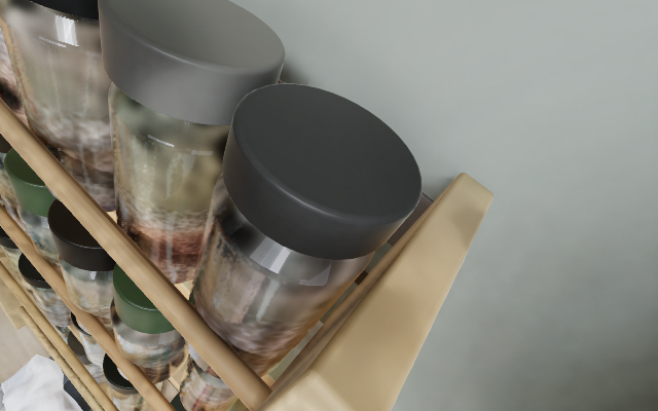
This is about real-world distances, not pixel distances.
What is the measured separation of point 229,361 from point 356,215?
0.066 metres

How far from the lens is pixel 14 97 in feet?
0.474

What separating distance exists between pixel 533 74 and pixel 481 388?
144mm

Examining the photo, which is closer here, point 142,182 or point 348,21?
point 142,182

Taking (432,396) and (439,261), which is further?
(432,396)

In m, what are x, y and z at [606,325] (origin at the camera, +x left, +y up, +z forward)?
(-0.098, -0.042, 0.117)

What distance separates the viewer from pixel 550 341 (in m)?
0.131

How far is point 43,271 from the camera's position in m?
0.207

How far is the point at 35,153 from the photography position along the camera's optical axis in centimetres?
11.4

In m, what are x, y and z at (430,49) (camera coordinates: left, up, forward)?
(-0.034, 0.053, 0.112)

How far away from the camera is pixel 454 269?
84mm

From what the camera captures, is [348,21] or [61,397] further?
[61,397]

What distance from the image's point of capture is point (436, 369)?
0.173m

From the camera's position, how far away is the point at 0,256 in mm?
354

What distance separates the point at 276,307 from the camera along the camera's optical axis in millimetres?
82

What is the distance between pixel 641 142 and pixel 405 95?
0.070m

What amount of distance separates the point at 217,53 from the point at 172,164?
0.034 meters
